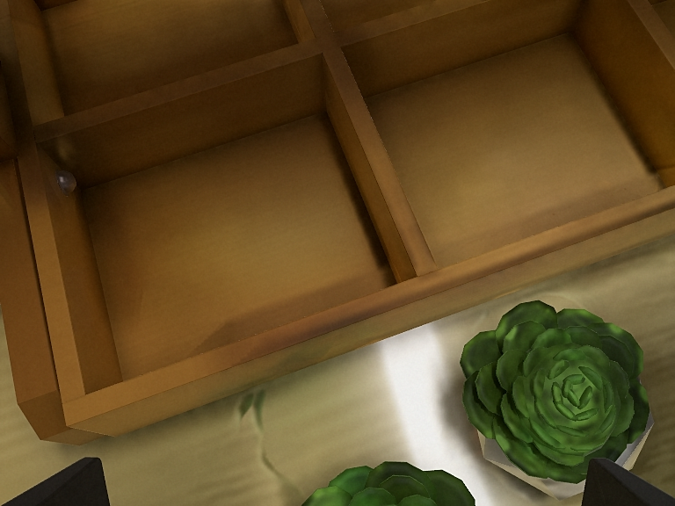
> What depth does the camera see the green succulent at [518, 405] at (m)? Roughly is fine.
Maybe 0.20 m.
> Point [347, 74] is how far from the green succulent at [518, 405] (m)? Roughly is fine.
0.15 m
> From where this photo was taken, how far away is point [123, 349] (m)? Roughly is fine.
Its depth is about 0.26 m.
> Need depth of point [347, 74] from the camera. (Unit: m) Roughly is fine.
0.26 m from the camera.
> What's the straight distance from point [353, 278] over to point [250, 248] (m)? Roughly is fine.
Approximately 0.05 m.
